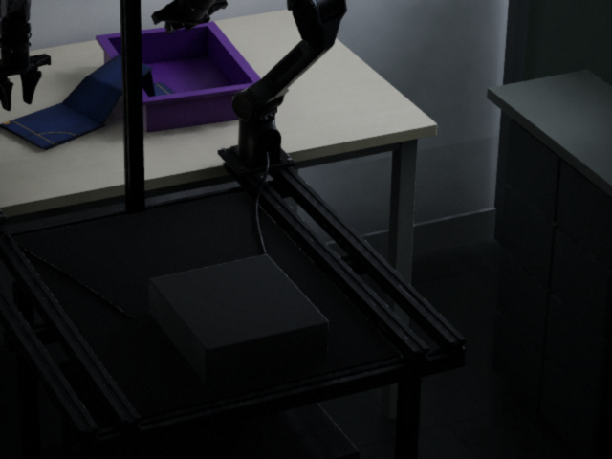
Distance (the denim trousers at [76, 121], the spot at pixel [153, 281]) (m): 0.79
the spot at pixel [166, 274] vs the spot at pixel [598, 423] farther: spot at pixel [598, 423]
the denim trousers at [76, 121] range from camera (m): 4.35
